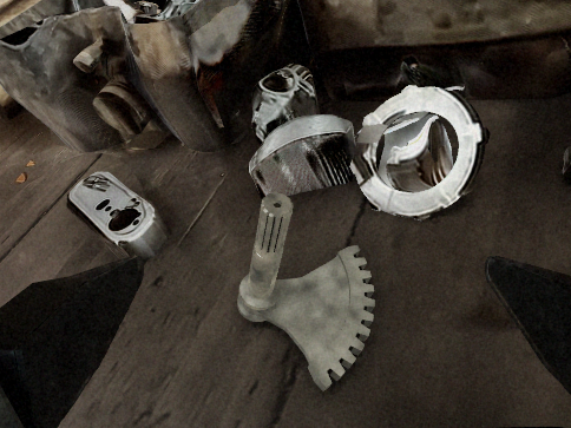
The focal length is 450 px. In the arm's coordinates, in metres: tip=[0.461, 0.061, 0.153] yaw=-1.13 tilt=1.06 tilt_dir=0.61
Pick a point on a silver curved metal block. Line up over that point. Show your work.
Silver curved metal block: pixel (300, 142)
Where the gripper would land: (384, 424)
Gap right in the picture ≈ -0.031 m
Gap up in the picture ≈ 0.200 m
Picture right, in the arm's axes = (cos(yaw), sin(yaw)) = (cos(-1.13), sin(-1.13)) = (0.427, -0.904)
Picture up, in the arm's axes = (-sin(yaw), cos(yaw)) = (0.904, 0.427)
Move = gap right · picture right + gap up · picture up = -0.031 · (0.427, -0.904) + 0.200 · (0.904, 0.427) = (0.168, 0.113) m
Goal = tip + move = (0.461, 0.061) + (0.168, 0.113) = (0.629, 0.174) m
Length of the move = √(0.168² + 0.113²) = 0.202 m
Already lined up (within 0.02 m)? 0.202 ≥ 0.02, so no
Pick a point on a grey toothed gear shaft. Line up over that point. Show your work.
Grey toothed gear shaft: pixel (310, 311)
Where the gripper would land: (384, 424)
Gap right in the picture ≈ -0.036 m
Gap up in the picture ≈ 0.068 m
Picture right, in the arm's axes = (cos(yaw), sin(yaw)) = (cos(-1.13), sin(-1.13)) = (0.427, -0.904)
Picture up, in the arm's axes = (-sin(yaw), cos(yaw)) = (0.904, 0.427)
Move = gap right · picture right + gap up · picture up = -0.036 · (0.427, -0.904) + 0.068 · (0.904, 0.427) = (0.046, 0.062) m
Goal = tip + move = (0.461, 0.061) + (0.046, 0.062) = (0.507, 0.123) m
Length of the move = √(0.046² + 0.062²) = 0.077 m
Already lined up (within 0.02 m)? 0.077 ≥ 0.02, so no
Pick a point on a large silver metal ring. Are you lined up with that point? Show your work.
Large silver metal ring: pixel (477, 133)
Where the gripper would land: (384, 424)
Gap right in the picture ≈ 0.097 m
Gap up in the picture ≈ 0.168 m
Picture right, in the arm's axes = (cos(yaw), sin(yaw)) = (cos(-1.13), sin(-1.13)) = (0.427, -0.904)
Picture up, in the arm's axes = (-sin(yaw), cos(yaw)) = (0.904, 0.427)
Move = gap right · picture right + gap up · picture up = 0.097 · (0.427, -0.904) + 0.168 · (0.904, 0.427) = (0.193, -0.016) m
Goal = tip + move = (0.461, 0.061) + (0.193, -0.016) = (0.654, 0.045) m
Length of the move = √(0.193² + (-0.016)²) = 0.194 m
Lined up (within 0.02 m)? 0.194 ≥ 0.02, so no
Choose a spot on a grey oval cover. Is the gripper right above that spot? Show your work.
Grey oval cover: pixel (109, 197)
Where the gripper would land: (384, 424)
Gap right in the picture ≈ -0.225 m
Gap up in the picture ≈ 0.216 m
Picture right, in the arm's axes = (cos(yaw), sin(yaw)) = (cos(-1.13), sin(-1.13)) = (0.427, -0.904)
Picture up, in the arm's axes = (-sin(yaw), cos(yaw)) = (0.904, 0.427)
Move = gap right · picture right + gap up · picture up = -0.225 · (0.427, -0.904) + 0.216 · (0.904, 0.427) = (0.099, 0.296) m
Goal = tip + move = (0.461, 0.061) + (0.099, 0.296) = (0.560, 0.357) m
Length of the move = √(0.099² + 0.296²) = 0.312 m
Lined up (within 0.02 m)? 0.312 ≥ 0.02, so no
